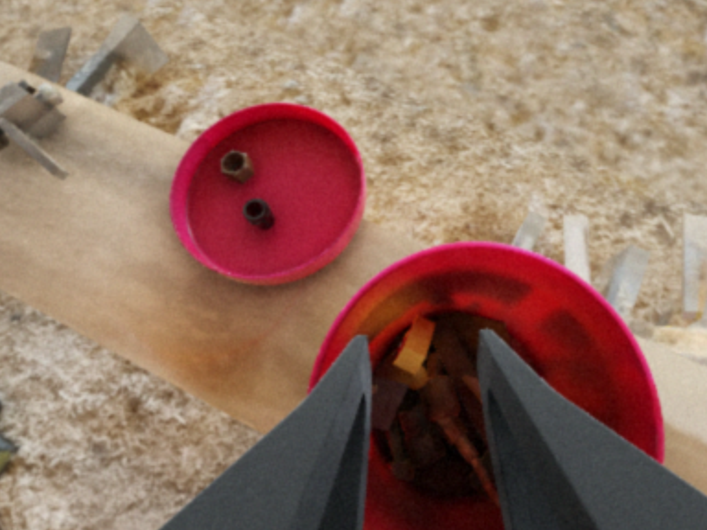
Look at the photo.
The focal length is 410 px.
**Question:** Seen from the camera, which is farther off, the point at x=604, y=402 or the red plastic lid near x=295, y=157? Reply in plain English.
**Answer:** Between the point at x=604, y=402 and the red plastic lid near x=295, y=157, the greater distance from the camera belongs to the red plastic lid near x=295, y=157.

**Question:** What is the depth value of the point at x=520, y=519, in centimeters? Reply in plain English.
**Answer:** The point at x=520, y=519 is at a depth of 8.1 cm.

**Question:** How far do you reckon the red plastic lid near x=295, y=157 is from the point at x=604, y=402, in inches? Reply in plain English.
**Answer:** Going straight from the red plastic lid near x=295, y=157 to the point at x=604, y=402 covers 8.8 in.

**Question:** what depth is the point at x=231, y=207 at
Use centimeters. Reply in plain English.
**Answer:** The z-distance from the camera to the point at x=231, y=207 is 27.6 cm.

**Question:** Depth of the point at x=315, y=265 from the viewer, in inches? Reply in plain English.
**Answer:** Seen from the camera, the point at x=315, y=265 lies at a depth of 9.7 in.

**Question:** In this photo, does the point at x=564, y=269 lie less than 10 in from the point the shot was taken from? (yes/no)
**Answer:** Yes.

